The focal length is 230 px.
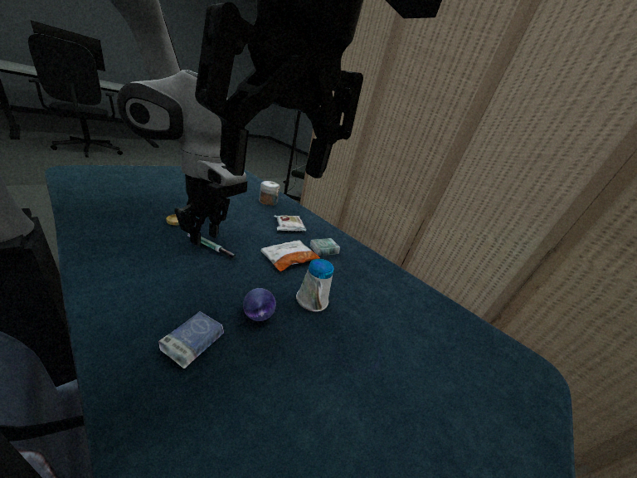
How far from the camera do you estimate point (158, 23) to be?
1.398 ft

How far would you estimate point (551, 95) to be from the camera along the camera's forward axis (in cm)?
73.4

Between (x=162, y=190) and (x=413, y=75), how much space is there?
1.20 m

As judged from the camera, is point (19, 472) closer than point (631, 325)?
Yes

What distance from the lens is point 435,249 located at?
3.725 feet

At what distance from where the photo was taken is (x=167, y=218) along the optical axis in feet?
2.11

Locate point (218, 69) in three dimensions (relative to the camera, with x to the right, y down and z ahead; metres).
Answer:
(-0.063, -0.107, 0.148)

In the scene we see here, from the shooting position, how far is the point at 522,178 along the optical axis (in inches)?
31.20

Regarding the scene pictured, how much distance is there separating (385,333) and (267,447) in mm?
286

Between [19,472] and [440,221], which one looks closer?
[19,472]

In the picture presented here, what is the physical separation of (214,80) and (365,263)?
1.988ft

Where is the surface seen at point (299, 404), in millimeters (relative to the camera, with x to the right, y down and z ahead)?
(-26, 233, 329)

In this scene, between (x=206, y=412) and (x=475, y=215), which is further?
(x=475, y=215)

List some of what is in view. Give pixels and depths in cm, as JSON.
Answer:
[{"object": "blue lid", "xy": [318, 268], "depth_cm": 45.5}, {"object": "purple ball", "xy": [259, 299], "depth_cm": 40.7}, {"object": "white snack packet", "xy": [284, 221], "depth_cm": 75.1}, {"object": "cylindrical container", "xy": [269, 197], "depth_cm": 87.8}]

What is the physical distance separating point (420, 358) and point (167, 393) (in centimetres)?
41.5

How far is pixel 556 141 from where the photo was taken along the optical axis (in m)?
0.71

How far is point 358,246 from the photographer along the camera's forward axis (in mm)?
778

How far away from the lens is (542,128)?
0.75m
